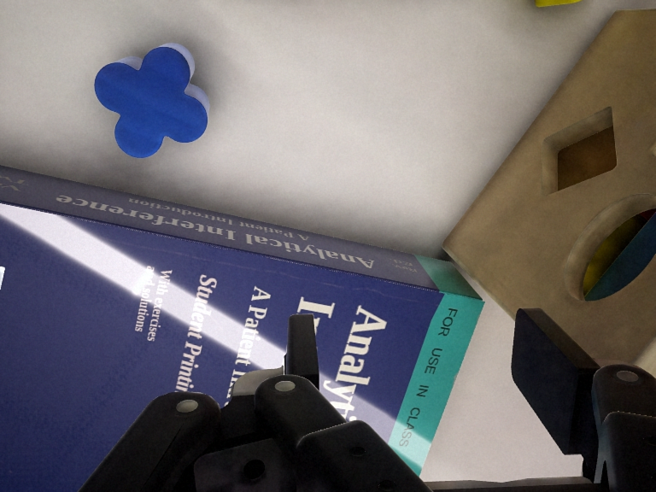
Relative to the camera, is the spot at pixel (360, 477) nearer than the blue block @ (165, 110)? Format: JSON Answer: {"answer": true}
Is distance camera to the spot at pixel (396, 328) smaller than 60 cm? Format: JSON Answer: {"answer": true}
Is the spot at pixel (72, 459) less than 20 cm from the camera? Format: JSON Answer: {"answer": false}
Which lies at the greater depth: the spot at pixel (166, 463) or the spot at pixel (372, 32)? Format: JSON Answer: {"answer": "spot at pixel (372, 32)"}
I want to know how far the spot at pixel (72, 459) is from the blue block @ (165, 110). Use cm. Format: JSON Answer: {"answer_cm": 16}
From this vantage point, how far off is the spot at pixel (454, 274)? Use cm. Format: JSON Answer: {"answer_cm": 30}
Please report the distance between the lens and the spot at pixel (252, 51). Use cm. Format: JSON Answer: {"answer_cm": 26}
